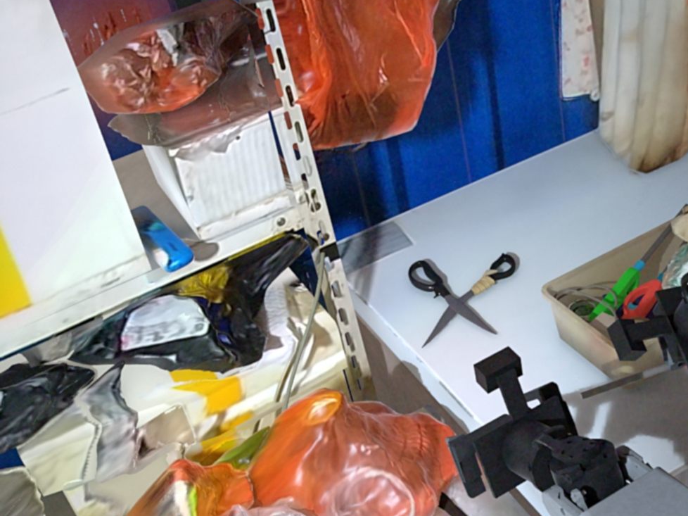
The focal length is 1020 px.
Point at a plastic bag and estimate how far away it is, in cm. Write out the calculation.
Position in the image: (134, 66)
Edges: (158, 17), (189, 102)
Size in the image = √((189 − 158)² + (102 − 17)²) = 90 px
True size ≈ 9.7 cm
Depth = focal length × true size / size in the image = 1020 × 9.7 / 90 = 109.9 cm
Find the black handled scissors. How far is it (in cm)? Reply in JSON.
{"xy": [459, 305], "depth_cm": 155.5}
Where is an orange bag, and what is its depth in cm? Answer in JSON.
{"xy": [323, 448], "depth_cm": 124.9}
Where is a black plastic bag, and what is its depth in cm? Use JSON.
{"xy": [203, 323], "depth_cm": 132.3}
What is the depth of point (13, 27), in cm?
106.6
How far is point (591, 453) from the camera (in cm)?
90.3
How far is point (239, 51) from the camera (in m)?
1.233
